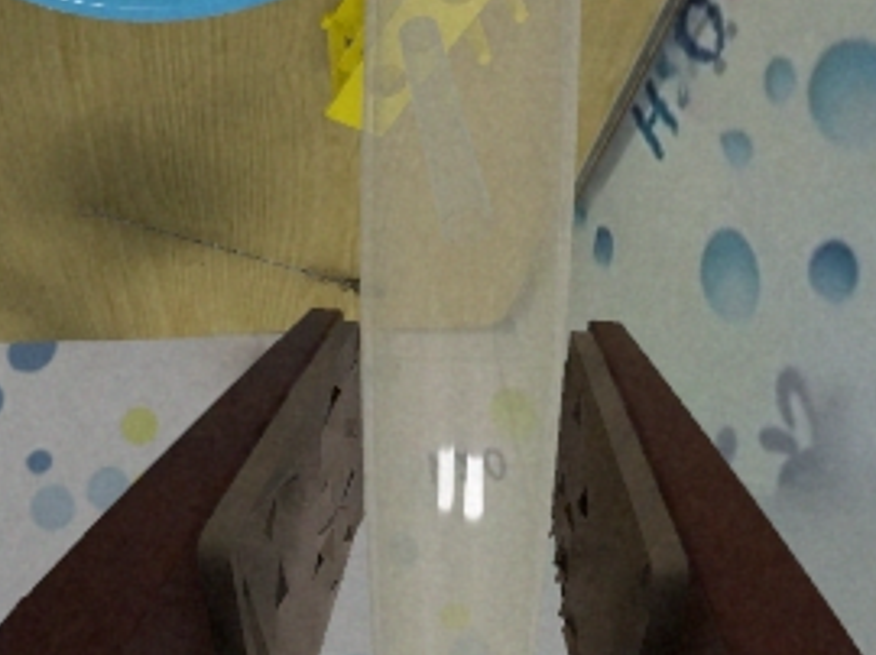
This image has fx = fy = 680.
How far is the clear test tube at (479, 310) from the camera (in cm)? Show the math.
True size ≈ 1.8 cm
Opposite edges: (360, 307), (567, 313)
Size in the image = √((567 − 360)² + (313 − 307)²) = 207 px
Depth = focal length × true size / size in the image = 680 × 1.8 / 207 = 5.9 cm
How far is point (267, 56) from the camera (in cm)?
38.7
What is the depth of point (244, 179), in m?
0.47
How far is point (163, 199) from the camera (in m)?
0.47
